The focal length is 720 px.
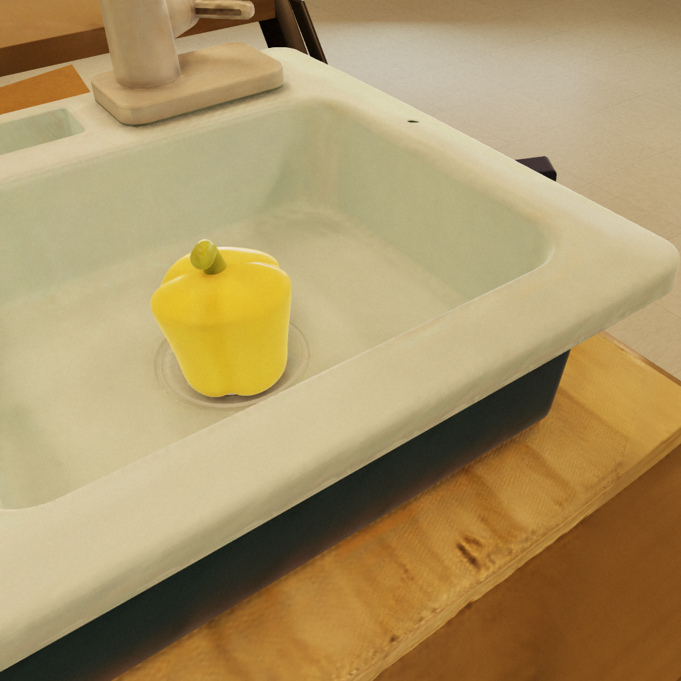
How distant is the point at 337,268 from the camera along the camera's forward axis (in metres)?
0.337

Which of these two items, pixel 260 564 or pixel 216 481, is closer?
pixel 216 481

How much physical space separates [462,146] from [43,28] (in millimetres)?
298

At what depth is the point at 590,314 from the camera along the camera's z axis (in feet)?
0.713

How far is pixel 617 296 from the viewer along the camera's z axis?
8.75 inches

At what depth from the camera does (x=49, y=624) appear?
5.90 inches

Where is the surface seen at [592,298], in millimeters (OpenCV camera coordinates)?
(77, -13, 220)

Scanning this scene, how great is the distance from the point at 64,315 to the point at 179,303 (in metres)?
0.094

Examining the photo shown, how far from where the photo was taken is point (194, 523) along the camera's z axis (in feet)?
0.531

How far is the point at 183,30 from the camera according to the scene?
34.9 centimetres

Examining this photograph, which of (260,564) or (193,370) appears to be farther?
(193,370)

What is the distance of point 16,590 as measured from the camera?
15.0 centimetres

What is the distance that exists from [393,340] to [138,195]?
0.555 ft

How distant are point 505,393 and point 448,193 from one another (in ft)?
0.298

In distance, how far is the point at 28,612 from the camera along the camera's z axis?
0.146m

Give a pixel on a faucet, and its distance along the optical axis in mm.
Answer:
[138, 101], 320 mm

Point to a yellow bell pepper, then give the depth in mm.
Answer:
(231, 342), 249 mm

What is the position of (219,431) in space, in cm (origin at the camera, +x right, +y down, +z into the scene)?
(-3.1, 2.3, 18.2)

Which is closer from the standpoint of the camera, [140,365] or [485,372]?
[485,372]
